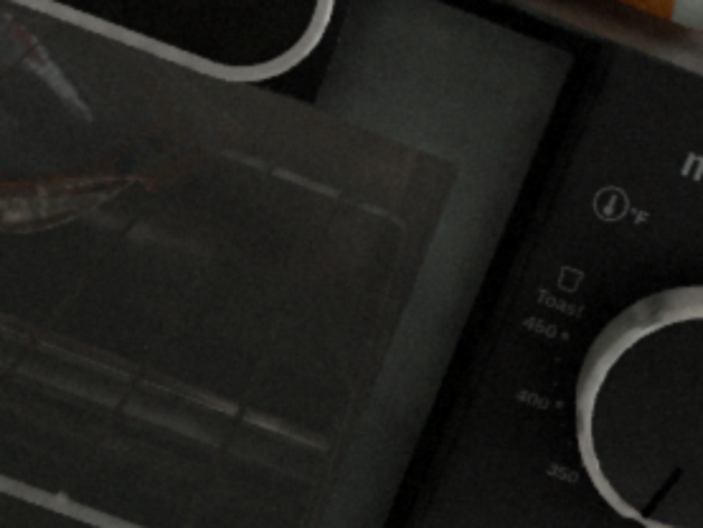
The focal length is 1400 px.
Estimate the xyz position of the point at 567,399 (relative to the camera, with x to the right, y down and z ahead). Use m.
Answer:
(0.038, 0.024, 0.245)

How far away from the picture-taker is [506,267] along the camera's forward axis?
0.25 m

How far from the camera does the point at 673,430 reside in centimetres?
22.5

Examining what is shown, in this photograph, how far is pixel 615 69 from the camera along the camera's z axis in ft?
0.75

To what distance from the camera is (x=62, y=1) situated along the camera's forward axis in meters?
0.20

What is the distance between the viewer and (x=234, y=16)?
19.7cm

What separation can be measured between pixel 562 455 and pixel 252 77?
93 mm

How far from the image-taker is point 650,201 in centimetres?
23.4

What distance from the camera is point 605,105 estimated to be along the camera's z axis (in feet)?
0.76

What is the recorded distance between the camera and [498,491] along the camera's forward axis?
0.25 m

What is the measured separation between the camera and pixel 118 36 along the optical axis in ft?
0.65

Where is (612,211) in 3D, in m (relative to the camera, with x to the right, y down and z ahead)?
(0.045, -0.009, 0.235)

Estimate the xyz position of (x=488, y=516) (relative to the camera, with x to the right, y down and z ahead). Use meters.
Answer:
(0.025, 0.045, 0.252)
